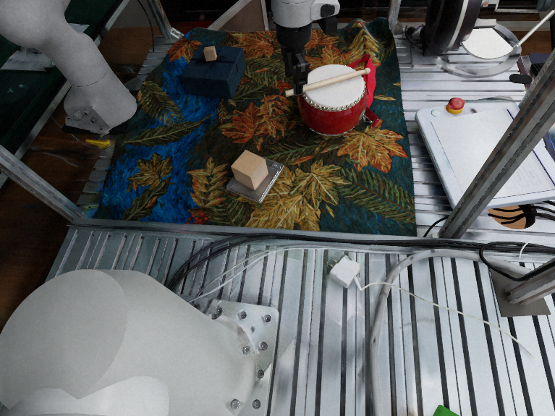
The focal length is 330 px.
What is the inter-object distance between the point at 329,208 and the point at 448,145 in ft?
1.05

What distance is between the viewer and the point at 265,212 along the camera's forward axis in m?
0.81

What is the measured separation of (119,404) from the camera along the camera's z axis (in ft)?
0.76

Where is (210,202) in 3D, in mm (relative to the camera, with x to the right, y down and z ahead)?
(-169, -14, 838)

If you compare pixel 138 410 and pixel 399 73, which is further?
pixel 399 73

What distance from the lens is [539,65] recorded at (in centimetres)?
92.1

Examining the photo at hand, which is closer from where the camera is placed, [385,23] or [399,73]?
[399,73]

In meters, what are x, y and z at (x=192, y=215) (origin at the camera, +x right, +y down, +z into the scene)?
(-0.214, 0.019, 0.825)

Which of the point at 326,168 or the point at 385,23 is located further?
the point at 385,23

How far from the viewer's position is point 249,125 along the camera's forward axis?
3.132 ft

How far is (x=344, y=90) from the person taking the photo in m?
0.82

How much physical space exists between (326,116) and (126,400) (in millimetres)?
730

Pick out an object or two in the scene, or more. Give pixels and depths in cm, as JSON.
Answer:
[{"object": "white power adapter", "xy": [342, 273], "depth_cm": 61.0}, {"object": "silver kitchen scale", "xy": [234, 186], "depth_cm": 83.4}, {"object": "red drum", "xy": [330, 109], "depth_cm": 81.2}, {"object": "dark blue gift box", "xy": [210, 92], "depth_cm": 101.2}, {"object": "wooden block", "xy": [242, 168], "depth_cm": 78.4}]

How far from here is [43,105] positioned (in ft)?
3.79

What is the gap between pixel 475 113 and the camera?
0.82 m

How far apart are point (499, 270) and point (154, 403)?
23.42 inches

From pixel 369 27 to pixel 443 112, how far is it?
18.00 inches

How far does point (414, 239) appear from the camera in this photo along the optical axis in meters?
0.65
